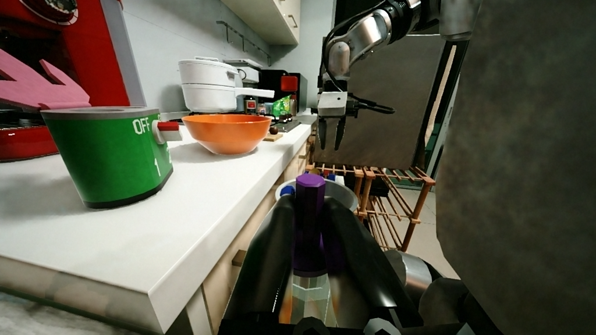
(1) Need depth of the surface at x=270, y=275 from the camera. I need it in centimetres.
Solution: 4.6 centimeters
(2) Using depth, how far is the white pot at x=203, y=94 from the green toy appliance at x=105, y=143 (centimetres)?
Solution: 57.2 centimeters
(3) Give the depth of the green toy appliance at x=105, y=143 relative to the camera. I need it in centimetres.
Solution: 13.8 centimeters
(4) For this image, determine the depth of the surface at x=151, y=243. I need it in centimetres.
Solution: 12.0 centimeters
(5) quick q: the orange bowl at x=229, y=135 under 14 centimeters from the cam? True or false?
Solution: false
(6) Which of the two, the white pot at x=203, y=94 or the surface at x=40, y=269, is further from the camera?
Solution: the white pot at x=203, y=94
(7) Measure the orange bowl at x=229, y=135 to the surface at x=40, y=269, straight line. I need it in centimetres.
Solution: 20.8 centimeters
